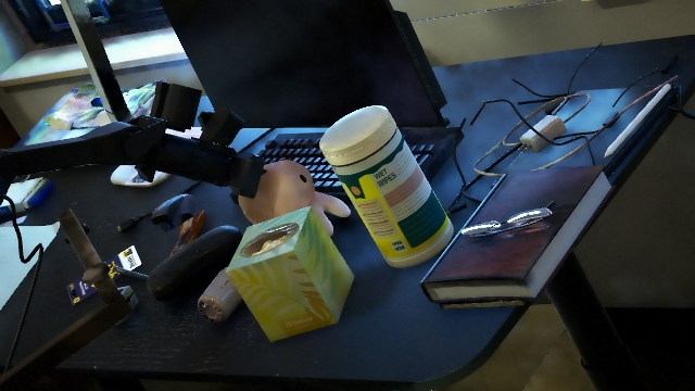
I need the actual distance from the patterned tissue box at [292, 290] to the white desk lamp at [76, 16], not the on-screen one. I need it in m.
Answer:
0.97 metres
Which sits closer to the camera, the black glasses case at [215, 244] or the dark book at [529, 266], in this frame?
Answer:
the dark book
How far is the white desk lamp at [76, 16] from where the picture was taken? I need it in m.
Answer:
3.33 metres
